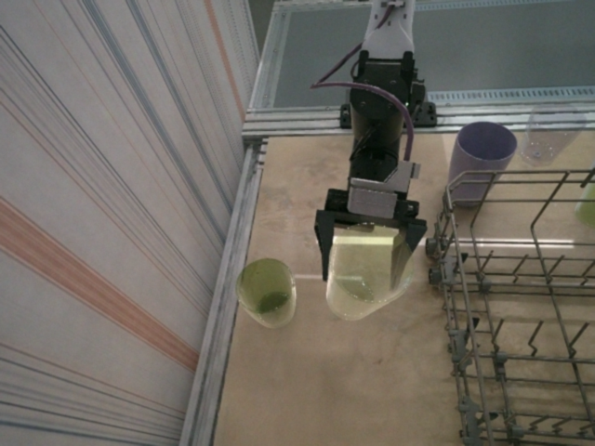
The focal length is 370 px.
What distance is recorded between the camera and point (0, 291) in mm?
267

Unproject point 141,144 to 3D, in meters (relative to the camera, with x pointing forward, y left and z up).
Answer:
(0.445, 0.186, 0.094)

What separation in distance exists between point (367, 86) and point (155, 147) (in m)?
0.279

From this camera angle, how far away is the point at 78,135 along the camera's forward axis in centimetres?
34.4

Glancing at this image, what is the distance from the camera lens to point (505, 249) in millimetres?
597

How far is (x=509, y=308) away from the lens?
1.786ft

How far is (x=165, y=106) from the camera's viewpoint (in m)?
0.501

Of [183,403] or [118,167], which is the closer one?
[118,167]

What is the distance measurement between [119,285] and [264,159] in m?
0.452

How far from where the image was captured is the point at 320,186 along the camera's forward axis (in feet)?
2.342

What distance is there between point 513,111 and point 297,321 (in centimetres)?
62.2

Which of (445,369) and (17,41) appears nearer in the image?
(17,41)

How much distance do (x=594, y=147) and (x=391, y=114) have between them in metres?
0.569

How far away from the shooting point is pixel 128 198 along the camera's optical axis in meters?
0.420

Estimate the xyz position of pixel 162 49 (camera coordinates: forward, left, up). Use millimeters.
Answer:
(490, 178, 228)

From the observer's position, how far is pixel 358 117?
1.229 feet

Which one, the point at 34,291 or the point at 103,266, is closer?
the point at 34,291

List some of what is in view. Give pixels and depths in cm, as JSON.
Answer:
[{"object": "green cup", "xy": [366, 277], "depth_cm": 47.6}, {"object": "clear cup", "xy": [548, 125], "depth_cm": 67.6}, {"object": "grey wire dish rack", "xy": [439, 279], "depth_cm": 55.0}]
